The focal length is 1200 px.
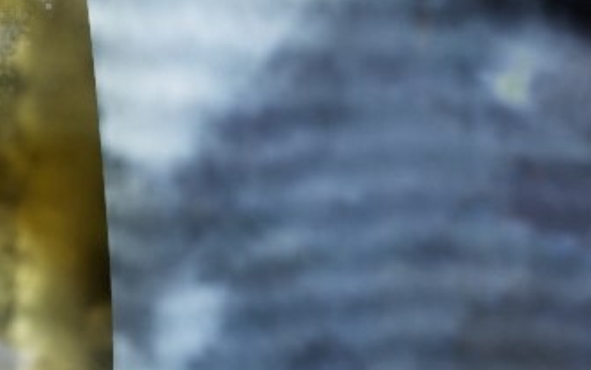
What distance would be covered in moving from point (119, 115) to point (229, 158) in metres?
0.013

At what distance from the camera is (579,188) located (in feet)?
0.445

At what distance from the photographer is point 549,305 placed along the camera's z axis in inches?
5.45

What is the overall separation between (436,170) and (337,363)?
2.6 centimetres

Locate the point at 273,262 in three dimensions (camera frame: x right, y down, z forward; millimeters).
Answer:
(-3, 9, 138)

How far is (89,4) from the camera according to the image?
0.130 m

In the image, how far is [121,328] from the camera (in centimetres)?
14.0

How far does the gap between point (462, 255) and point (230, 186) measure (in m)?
0.027

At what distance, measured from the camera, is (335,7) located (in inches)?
5.15

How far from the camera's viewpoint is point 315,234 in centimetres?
13.7

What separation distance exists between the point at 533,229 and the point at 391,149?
1.8 centimetres

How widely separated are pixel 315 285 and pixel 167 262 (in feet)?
0.057

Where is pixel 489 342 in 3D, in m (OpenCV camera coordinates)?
(0.022, 0.018, 0.140)

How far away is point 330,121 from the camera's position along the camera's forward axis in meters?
0.134

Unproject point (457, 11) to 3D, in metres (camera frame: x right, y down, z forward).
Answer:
(0.017, -0.018, 0.131)

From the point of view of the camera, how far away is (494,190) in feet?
0.446

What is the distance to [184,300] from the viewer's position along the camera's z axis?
5.46 inches

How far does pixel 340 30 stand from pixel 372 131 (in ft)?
0.038
